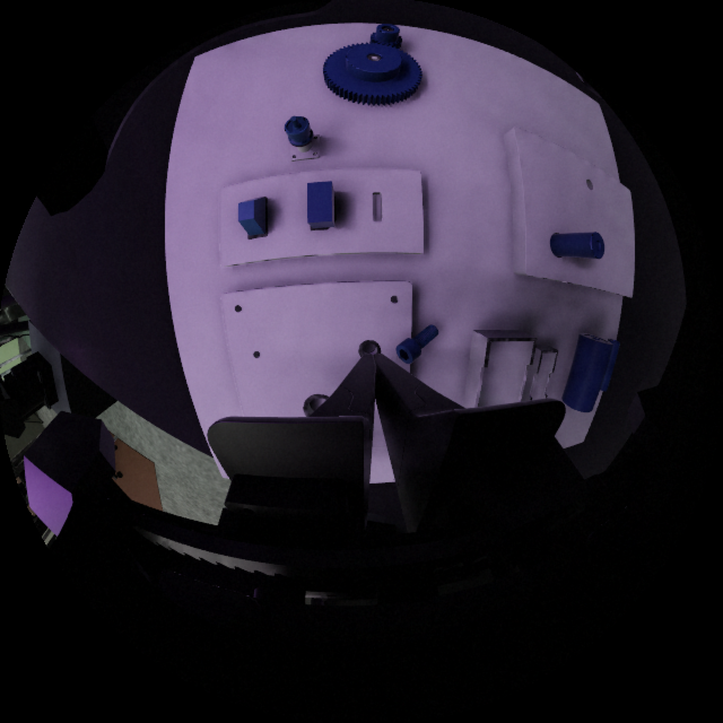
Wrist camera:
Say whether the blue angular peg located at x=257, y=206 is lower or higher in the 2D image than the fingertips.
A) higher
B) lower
A) higher
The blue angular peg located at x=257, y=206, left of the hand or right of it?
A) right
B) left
B) left
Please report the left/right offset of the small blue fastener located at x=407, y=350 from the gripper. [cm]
2.0 cm to the right.
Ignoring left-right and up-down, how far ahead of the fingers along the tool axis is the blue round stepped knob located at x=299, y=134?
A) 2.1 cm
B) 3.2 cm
B) 3.2 cm
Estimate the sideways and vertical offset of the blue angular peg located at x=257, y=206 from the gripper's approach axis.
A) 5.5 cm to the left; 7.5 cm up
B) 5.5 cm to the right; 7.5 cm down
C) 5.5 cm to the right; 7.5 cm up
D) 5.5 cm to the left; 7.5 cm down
A) 5.5 cm to the left; 7.5 cm up
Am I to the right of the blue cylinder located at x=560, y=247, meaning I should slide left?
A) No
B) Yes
A) No
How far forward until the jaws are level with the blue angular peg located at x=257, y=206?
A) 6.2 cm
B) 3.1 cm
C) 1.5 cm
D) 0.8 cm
B) 3.1 cm
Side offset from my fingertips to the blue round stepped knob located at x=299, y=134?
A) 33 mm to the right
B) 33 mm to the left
B) 33 mm to the left
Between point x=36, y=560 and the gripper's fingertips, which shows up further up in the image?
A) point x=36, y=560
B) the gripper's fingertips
B) the gripper's fingertips
